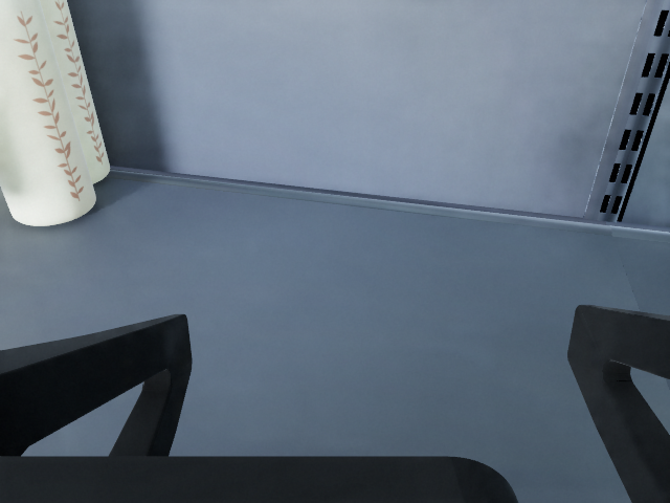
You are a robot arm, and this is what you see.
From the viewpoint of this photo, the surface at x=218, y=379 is 9.7 in away.
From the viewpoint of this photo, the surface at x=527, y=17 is 12.8 in away.
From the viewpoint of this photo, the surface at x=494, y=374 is 9.8 in away.
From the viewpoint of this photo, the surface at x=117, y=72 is 16.3 in away.
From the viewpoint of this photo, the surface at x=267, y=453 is 8.3 in away.
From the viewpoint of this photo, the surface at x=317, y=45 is 14.3 in away.
